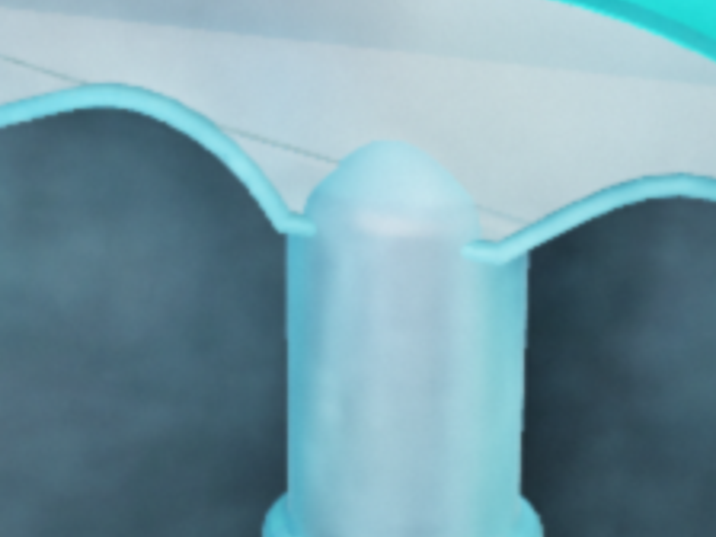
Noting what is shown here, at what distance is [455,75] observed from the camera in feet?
0.393

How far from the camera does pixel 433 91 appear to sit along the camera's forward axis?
0.395ft

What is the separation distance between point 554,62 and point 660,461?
0.049 metres

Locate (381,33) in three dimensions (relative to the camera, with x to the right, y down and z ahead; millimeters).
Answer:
(1, -14, 120)

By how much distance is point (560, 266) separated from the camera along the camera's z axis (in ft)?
0.496

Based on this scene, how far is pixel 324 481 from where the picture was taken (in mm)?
128

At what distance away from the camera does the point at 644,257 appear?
15.1 cm

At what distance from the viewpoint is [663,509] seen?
0.158m

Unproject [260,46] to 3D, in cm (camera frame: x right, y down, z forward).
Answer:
(-0.6, -1.3, 12.2)

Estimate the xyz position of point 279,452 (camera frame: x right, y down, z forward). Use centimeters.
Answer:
(-0.6, 1.4, 15.7)

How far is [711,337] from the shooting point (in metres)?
0.153

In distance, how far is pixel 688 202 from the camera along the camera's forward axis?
14.9cm

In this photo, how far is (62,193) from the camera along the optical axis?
0.151m
